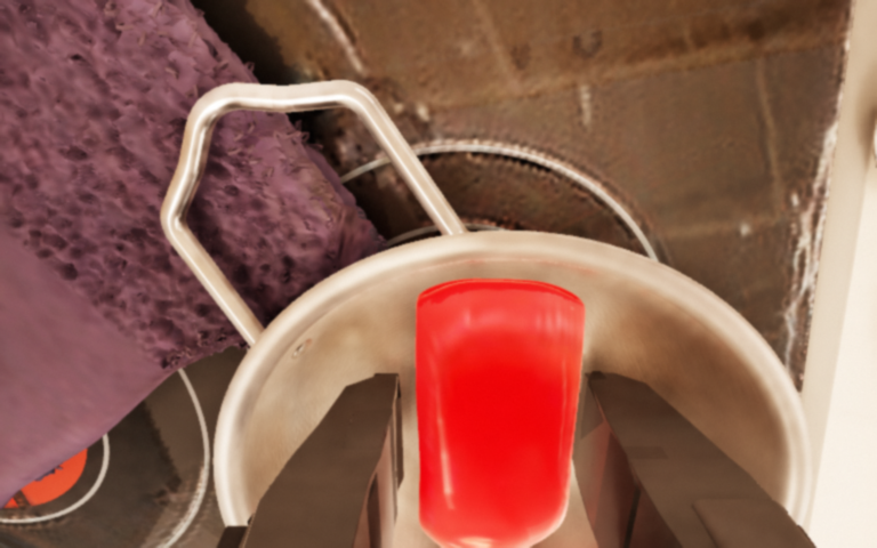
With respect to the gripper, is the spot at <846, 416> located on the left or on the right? right
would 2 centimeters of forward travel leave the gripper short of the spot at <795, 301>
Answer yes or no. No
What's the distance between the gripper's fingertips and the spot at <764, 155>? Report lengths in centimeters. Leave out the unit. 7.2
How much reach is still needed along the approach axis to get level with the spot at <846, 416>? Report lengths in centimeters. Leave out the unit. 1.2
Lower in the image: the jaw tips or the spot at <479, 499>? The spot at <479, 499>
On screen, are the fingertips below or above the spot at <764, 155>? Below
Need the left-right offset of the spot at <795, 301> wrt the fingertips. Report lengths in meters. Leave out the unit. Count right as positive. 0.064
